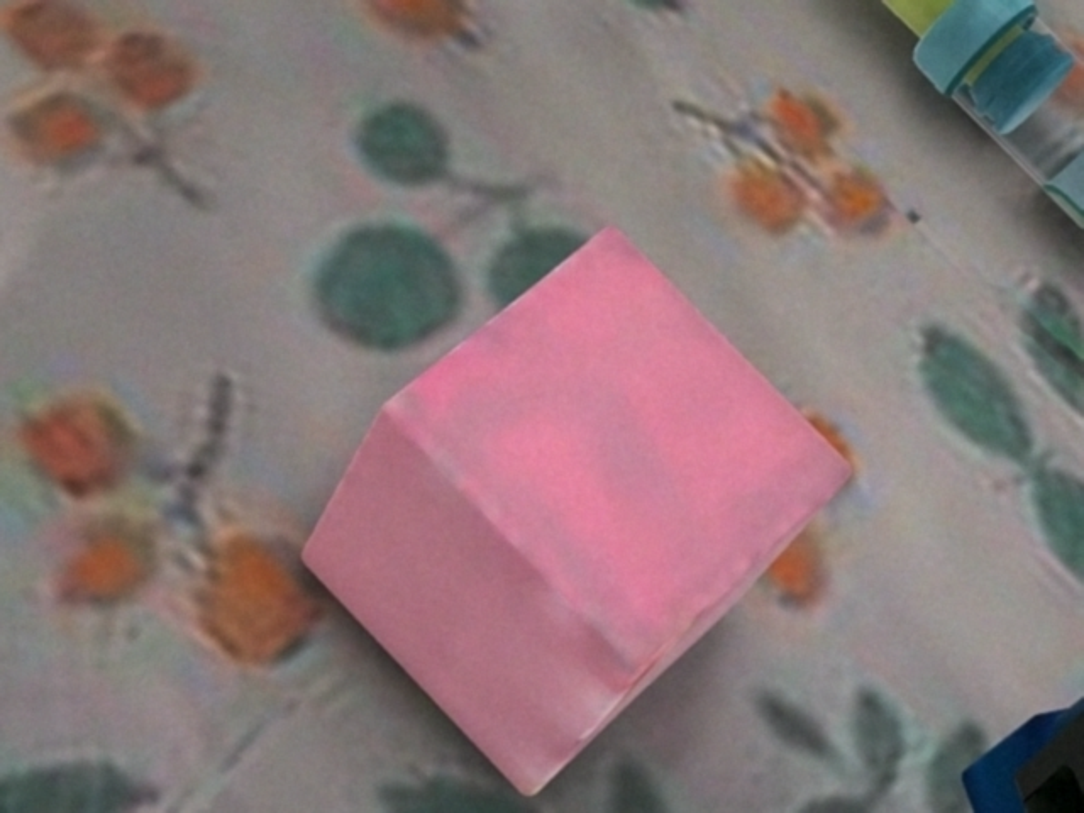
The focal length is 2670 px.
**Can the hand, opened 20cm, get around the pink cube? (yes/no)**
Yes.

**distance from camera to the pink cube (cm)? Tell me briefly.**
52.0cm from the camera.

